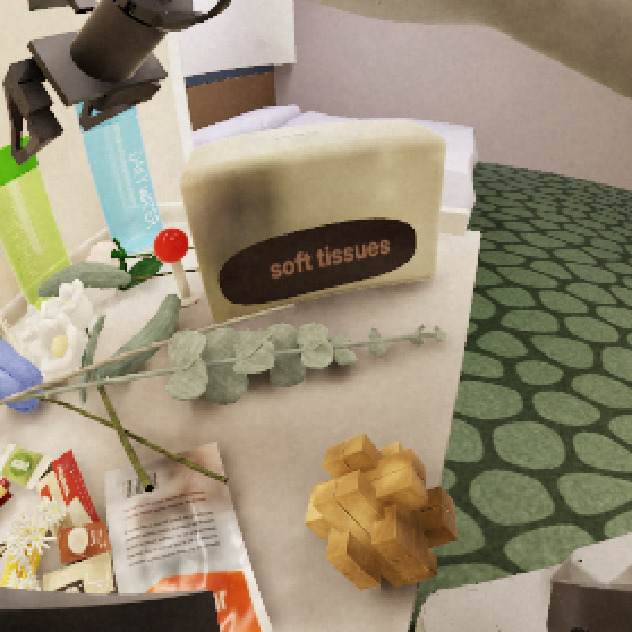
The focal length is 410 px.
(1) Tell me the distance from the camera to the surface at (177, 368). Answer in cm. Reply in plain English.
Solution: The z-distance from the camera to the surface at (177, 368) is 24.8 centimeters.
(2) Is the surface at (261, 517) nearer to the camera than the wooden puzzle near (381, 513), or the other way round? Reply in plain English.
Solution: Looking at the wooden puzzle near (381, 513) and the surface at (261, 517), what sits nearer the lens is the wooden puzzle near (381, 513).
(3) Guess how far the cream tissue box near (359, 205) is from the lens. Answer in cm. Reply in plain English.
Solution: The depth at the cream tissue box near (359, 205) is 29.3 centimeters.
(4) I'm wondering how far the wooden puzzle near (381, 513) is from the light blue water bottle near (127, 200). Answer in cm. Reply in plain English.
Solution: The light blue water bottle near (127, 200) and the wooden puzzle near (381, 513) are 44.4 centimeters apart.
